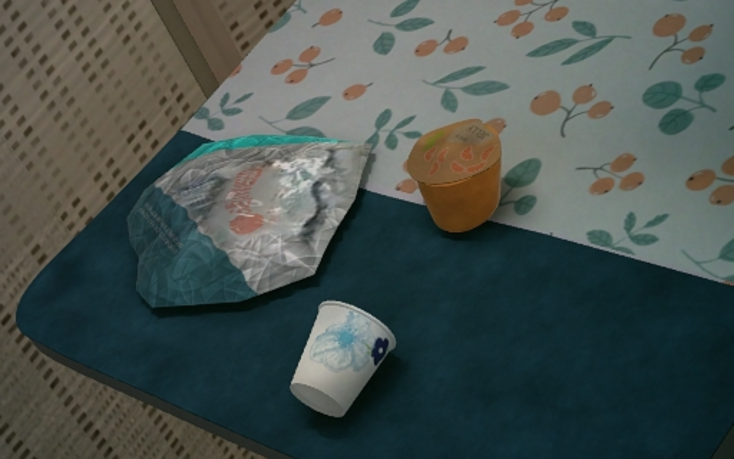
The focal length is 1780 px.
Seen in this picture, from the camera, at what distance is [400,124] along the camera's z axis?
1.593 meters

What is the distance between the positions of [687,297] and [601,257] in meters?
0.091

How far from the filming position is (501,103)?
1.554 metres

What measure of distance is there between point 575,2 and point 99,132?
0.568m

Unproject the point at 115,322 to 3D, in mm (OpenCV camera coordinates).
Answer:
(-220, 81, 1557)

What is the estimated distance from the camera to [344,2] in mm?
1779

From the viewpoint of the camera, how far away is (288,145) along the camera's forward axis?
1.603 metres

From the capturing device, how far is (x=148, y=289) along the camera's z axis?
5.068 feet

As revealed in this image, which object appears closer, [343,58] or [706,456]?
[706,456]

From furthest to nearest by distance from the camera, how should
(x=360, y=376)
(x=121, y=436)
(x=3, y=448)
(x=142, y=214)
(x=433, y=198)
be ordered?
(x=121, y=436) > (x=3, y=448) > (x=142, y=214) > (x=433, y=198) > (x=360, y=376)

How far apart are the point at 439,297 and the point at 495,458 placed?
0.185 metres

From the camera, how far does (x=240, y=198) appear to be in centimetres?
155.3

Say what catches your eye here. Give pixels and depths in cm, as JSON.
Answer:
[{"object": "white paper cup", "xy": [360, 344], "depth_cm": 133.7}, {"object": "snack bag", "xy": [208, 235], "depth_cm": 153.6}, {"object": "orange jelly cup", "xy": [456, 197], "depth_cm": 142.0}]

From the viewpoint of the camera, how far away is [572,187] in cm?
143.6

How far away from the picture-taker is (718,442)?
3.903ft

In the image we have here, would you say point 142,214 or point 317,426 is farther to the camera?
point 142,214

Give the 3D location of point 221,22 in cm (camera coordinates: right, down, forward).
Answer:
(-16.4, -23.4, 201.1)

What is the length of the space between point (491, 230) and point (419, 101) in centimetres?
21.0
